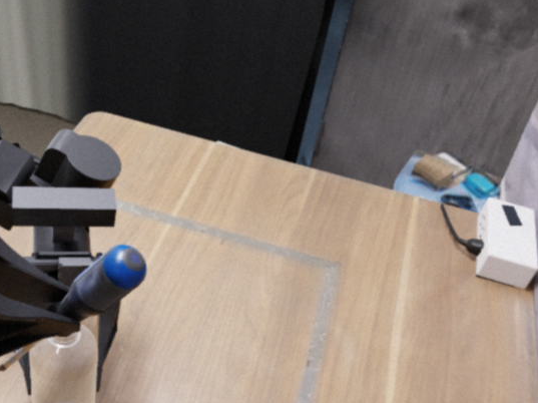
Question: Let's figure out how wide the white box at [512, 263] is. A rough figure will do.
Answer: 8 cm

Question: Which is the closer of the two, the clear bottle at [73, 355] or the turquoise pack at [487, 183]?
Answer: The clear bottle

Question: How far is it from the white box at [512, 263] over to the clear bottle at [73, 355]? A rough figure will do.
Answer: 65 cm

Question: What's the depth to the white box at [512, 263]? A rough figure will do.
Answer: 97 cm

